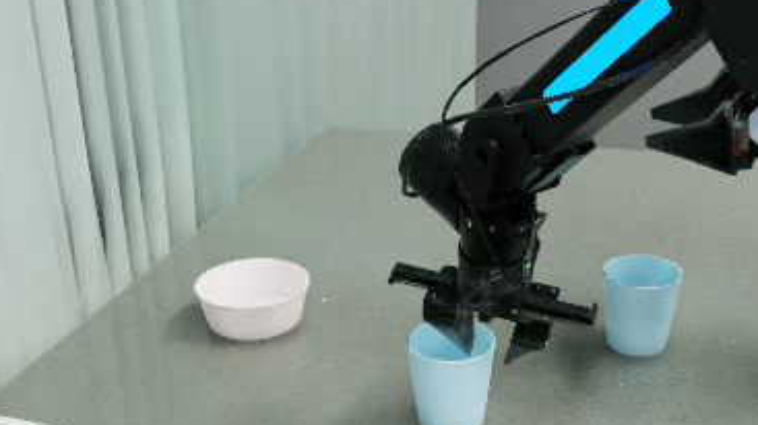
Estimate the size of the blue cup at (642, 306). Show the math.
Physical size ≈ 10.6 cm
Edge pixels: (642, 256), (642, 356)
Size in pixels = 356 - 256 = 100 px
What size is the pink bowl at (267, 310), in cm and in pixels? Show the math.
Physical size ≈ 10.9 cm
Edge pixels: (198, 299), (303, 299)
Size in pixels = 303 - 198 = 105 px
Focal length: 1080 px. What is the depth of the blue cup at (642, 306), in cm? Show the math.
Depth = focal length · physical size / size in pixels = 1080 · 10.6 / 100 = 114.5 cm
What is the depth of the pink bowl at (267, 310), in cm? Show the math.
Depth = focal length · physical size / size in pixels = 1080 · 10.9 / 105 = 112.1 cm
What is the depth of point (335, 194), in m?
1.533
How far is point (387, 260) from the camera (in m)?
1.324
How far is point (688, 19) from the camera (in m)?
0.598
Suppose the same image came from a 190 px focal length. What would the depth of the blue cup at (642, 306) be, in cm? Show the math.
Depth = focal length · physical size / size in pixels = 190 · 10.6 / 100 = 20.1 cm
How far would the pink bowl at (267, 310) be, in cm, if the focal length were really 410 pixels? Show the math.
Depth = focal length · physical size / size in pixels = 410 · 10.9 / 105 = 42.6 cm
